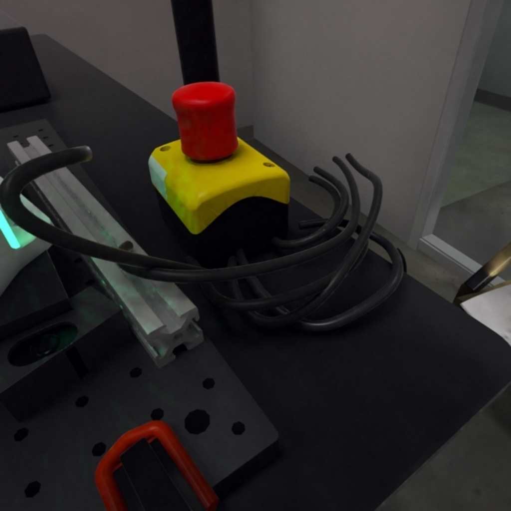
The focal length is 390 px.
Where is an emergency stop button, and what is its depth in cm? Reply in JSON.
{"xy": [199, 128], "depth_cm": 22.7}
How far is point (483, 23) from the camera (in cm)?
108.5
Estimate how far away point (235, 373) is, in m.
0.201
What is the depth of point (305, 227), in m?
0.278
